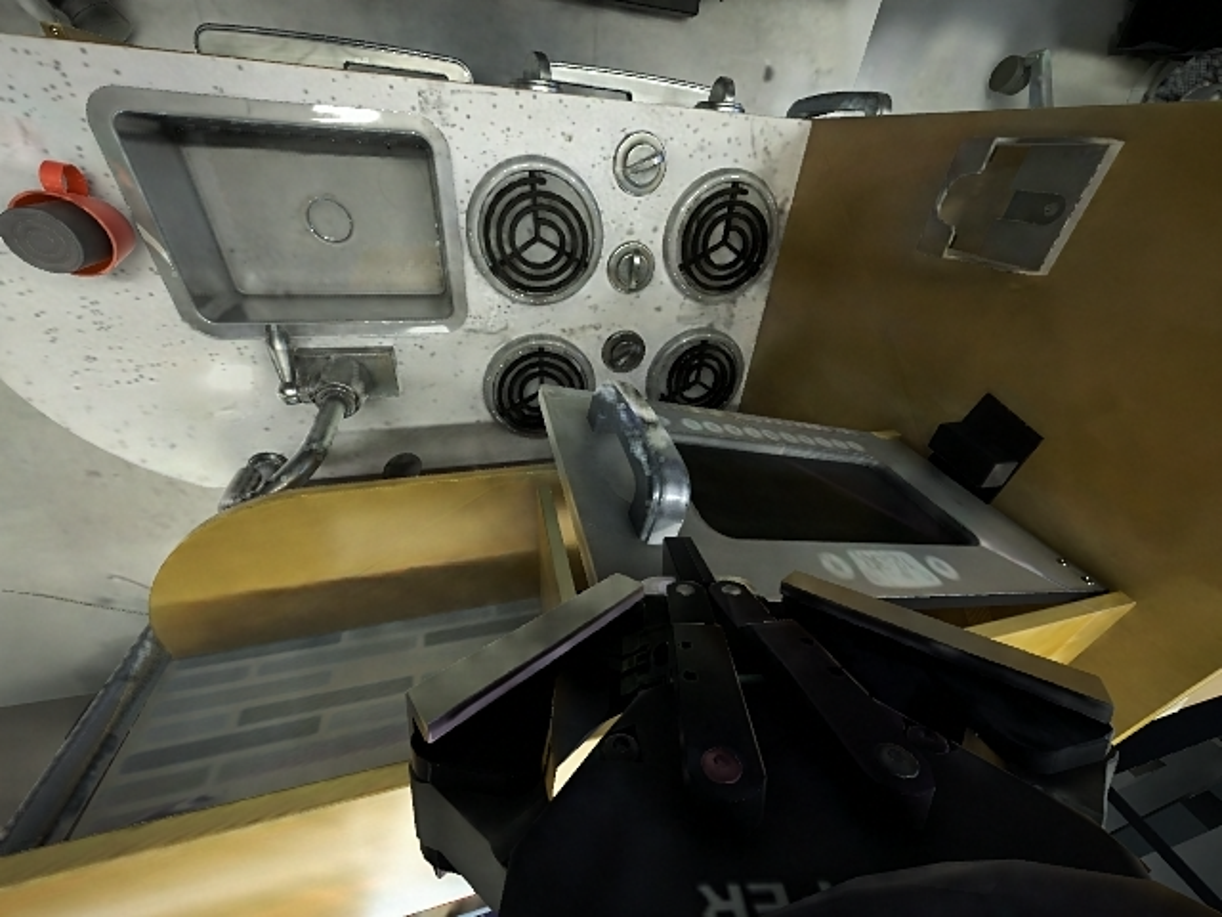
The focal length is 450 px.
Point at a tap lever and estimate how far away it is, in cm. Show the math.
Pixel: (275, 344)
Edge pixels: (273, 323), (297, 404)
Size in the image = √((297 − 273)² + (404 − 323)²) = 84 px
Real size ≈ 7.5 cm
Distance from the camera = focal length × real size ÷ size in the image = 450 × 7.5 ÷ 84 = 40.2 cm
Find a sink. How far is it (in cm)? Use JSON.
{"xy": [291, 245], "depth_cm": 46.1}
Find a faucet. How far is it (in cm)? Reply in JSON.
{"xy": [306, 459], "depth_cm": 34.4}
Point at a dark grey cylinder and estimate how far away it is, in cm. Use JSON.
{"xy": [75, 247], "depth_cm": 32.3}
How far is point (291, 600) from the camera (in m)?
0.321
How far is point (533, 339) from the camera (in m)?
0.500
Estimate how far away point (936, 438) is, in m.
0.337
